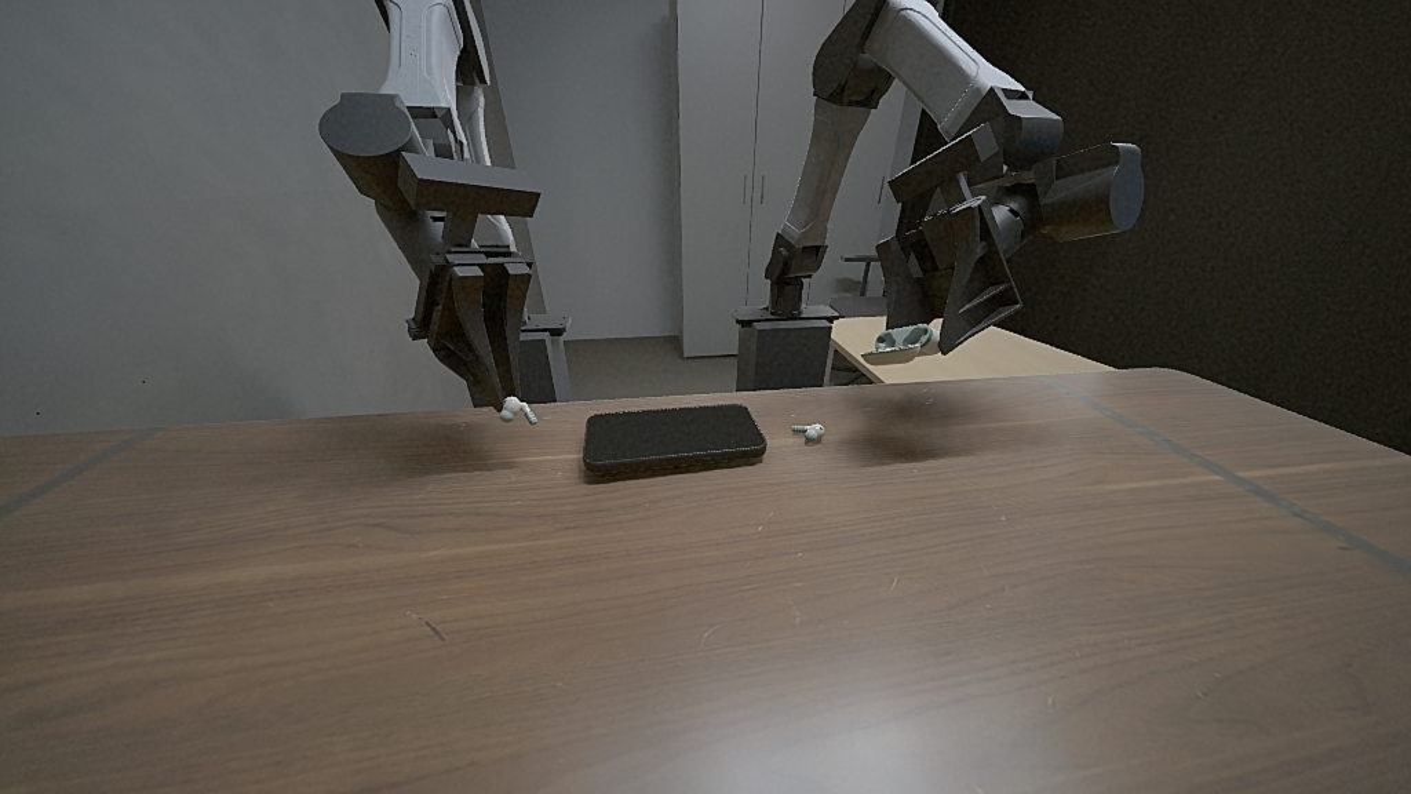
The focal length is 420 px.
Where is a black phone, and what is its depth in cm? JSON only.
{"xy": [620, 434], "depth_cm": 39.9}
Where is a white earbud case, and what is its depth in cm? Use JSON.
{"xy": [896, 346], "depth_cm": 38.3}
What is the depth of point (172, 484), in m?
0.362
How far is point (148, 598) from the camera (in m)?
0.266
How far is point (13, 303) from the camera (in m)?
0.497
